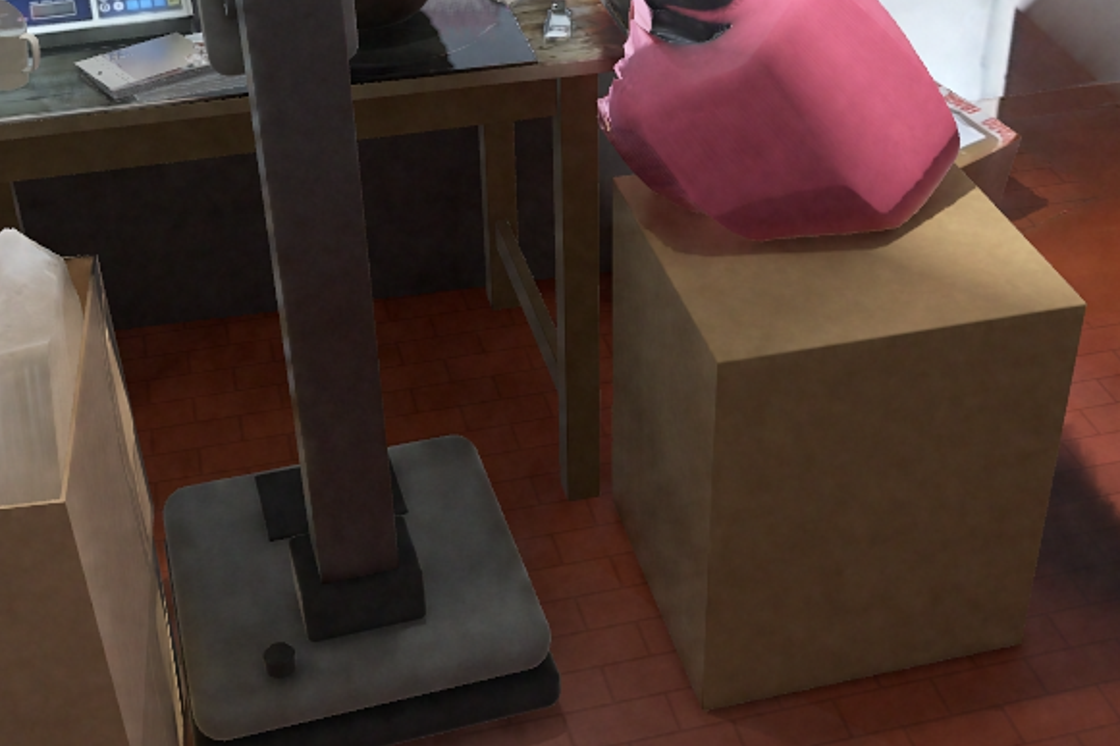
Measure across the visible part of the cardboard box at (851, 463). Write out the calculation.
True size ~ 64.4 cm
Edges: (844, 233), (859, 678)
Size in pixels = sqrt((859 - 844)**2 + (678 - 233)**2) = 445 px
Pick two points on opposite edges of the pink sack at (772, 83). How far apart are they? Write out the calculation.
True size ~ 48.8 cm
Edges: (628, 14), (949, 169)
Size in pixels = sqrt((949 - 628)**2 + (169 - 14)**2) = 356 px
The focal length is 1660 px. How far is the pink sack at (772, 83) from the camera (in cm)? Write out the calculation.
Depth = focal length * true size / size in pixels = 1660 * 48.8 / 356 = 227.6 cm
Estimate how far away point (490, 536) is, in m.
2.343
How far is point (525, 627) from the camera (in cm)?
220.3
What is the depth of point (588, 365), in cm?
255.8
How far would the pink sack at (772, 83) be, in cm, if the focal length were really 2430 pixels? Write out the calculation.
Depth = focal length * true size / size in pixels = 2430 * 48.8 / 356 = 333.1 cm
